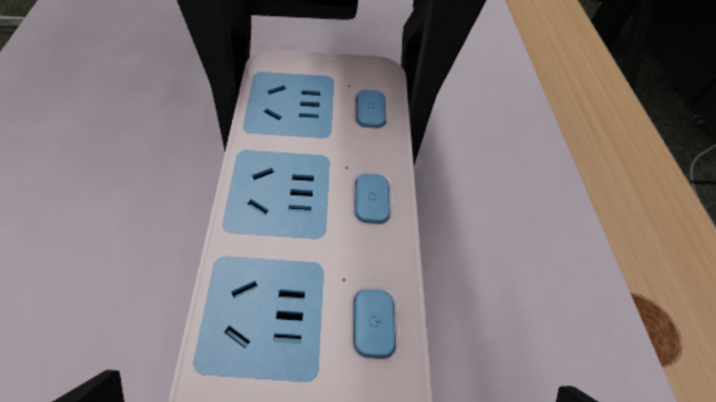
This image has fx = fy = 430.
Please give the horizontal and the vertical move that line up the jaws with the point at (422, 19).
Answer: 3.3 cm right, then 8.5 cm up
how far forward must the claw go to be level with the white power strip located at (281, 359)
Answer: 1.7 cm
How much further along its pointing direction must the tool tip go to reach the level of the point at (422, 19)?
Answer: 10.0 cm
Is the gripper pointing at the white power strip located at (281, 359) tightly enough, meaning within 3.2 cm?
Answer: Yes
